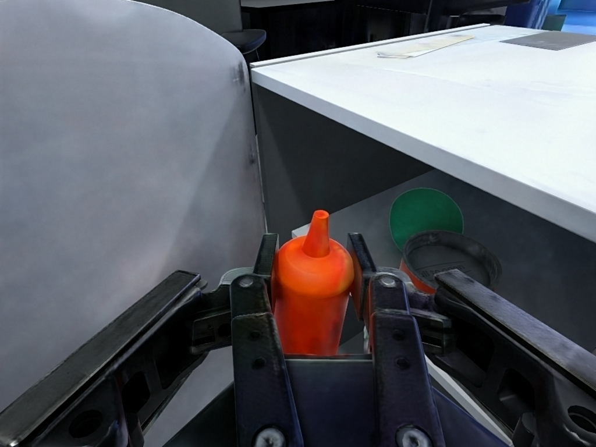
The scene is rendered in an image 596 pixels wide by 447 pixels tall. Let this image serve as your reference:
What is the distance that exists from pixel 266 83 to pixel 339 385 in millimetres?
204

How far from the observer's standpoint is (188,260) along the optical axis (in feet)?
0.778

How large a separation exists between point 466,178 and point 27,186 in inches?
6.86

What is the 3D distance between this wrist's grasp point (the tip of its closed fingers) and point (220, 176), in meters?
0.118

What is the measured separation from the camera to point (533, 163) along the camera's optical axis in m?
0.119

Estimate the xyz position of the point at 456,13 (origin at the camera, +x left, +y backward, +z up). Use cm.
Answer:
(-51.7, -108.3, 68.7)

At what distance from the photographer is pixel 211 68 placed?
0.682 feet

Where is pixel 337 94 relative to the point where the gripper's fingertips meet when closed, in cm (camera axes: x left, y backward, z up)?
(-1.6, -2.9, 8.6)

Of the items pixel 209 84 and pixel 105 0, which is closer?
pixel 105 0

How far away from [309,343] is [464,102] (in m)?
0.144

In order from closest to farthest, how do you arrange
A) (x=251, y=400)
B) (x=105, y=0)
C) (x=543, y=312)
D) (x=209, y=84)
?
(x=251, y=400) → (x=105, y=0) → (x=209, y=84) → (x=543, y=312)

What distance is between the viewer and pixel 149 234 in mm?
198

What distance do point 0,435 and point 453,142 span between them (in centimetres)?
15.6

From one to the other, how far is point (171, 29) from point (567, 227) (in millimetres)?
197

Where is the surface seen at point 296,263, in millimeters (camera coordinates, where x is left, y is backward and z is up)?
(1, -131, -16)

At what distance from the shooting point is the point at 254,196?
11.62 inches

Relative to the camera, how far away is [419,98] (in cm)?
17.8

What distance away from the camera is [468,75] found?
0.210 meters

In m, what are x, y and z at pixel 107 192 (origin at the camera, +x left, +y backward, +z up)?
(0.096, -0.167, 0.016)

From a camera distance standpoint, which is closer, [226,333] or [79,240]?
[226,333]

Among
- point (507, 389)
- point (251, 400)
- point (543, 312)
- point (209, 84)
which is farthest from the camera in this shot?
point (543, 312)

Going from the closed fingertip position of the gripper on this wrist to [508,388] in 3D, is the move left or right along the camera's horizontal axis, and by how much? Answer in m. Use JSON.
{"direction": "right", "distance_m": 0.053}

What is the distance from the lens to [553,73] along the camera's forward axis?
8.22 inches

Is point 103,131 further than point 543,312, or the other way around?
point 543,312

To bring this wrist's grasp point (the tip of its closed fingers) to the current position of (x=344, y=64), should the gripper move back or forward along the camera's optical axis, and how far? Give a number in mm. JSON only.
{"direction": "forward", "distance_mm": 83}

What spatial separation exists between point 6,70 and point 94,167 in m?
0.048

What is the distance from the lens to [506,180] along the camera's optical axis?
113mm
